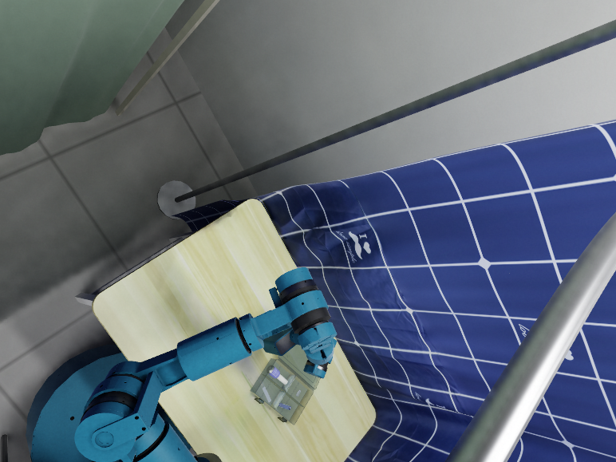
- Which is nearer to the camera, would you say: the point at x=229, y=105 or the point at x=248, y=354? Answer in a sentence.
- Looking at the point at x=229, y=105 and the point at x=248, y=354, the camera sits closer to the point at x=248, y=354.
- Quick one: depth of the point at x=369, y=152? Answer in a sentence.
- The image puts the point at x=369, y=152 at a depth of 1.64 metres.
- How far back from the lens is the point at x=84, y=58? Tell me briefly.
- The point at x=84, y=58 is at a depth of 1.20 metres.
- What's the as-the-crow-flies distance from the point at x=229, y=105 to the point at x=369, y=152? Answer in a sentence.
- A string stretched from the point at x=229, y=105 to the point at x=369, y=152 would measure 0.80 metres.
- Can you tell if the point at x=219, y=440 is closer to the camera than the point at x=86, y=203?
- Yes
- I want to know how far the point at x=297, y=444 is from the camera. Answer in a sentence.
- The point at x=297, y=444 appears at a camera distance of 1.50 metres.
